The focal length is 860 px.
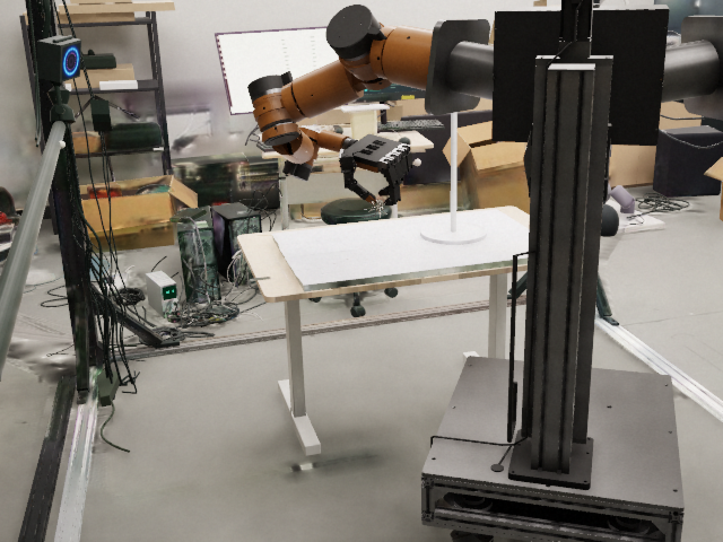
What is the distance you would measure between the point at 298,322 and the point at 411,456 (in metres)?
0.545

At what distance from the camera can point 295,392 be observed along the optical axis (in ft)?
9.128

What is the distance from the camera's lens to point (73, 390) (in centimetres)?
309.0

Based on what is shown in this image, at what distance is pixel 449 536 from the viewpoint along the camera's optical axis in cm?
226.5

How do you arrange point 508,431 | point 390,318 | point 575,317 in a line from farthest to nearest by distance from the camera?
point 390,318
point 508,431
point 575,317

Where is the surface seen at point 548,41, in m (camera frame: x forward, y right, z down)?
(1.716, 0.375, -0.461)

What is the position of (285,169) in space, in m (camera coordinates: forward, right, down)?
(2.430, -0.216, -0.287)

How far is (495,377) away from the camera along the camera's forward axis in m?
2.251

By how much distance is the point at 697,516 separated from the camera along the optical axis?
231.6 cm

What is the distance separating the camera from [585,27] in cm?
157.3

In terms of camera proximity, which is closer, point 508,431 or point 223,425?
point 508,431

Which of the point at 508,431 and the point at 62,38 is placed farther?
the point at 62,38

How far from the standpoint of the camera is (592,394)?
2.149m

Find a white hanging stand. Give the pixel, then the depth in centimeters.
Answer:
(458, 236), 262.5 centimeters

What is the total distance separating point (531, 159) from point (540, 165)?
0.061 m

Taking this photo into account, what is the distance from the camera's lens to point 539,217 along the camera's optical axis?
67.10 inches

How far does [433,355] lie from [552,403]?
156.6cm

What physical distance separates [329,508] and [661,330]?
174.1 centimetres
